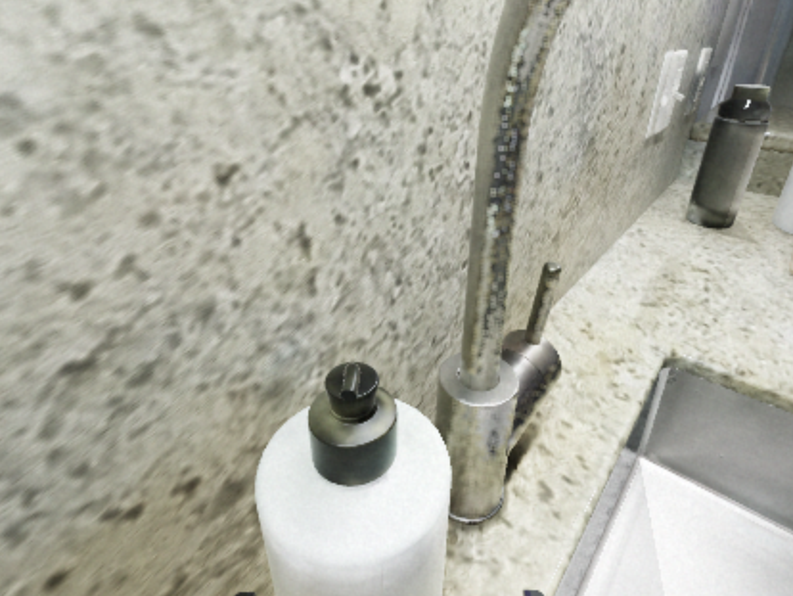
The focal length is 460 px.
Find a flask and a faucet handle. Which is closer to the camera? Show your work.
Flask: pixel (711, 194), depth: about 73.2 cm
Faucet handle: pixel (527, 342), depth: about 34.3 cm
Compare the depths: 34.3 < 73.2
Closer: faucet handle
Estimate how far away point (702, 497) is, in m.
0.492
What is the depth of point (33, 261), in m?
0.127
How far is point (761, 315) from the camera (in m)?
0.531
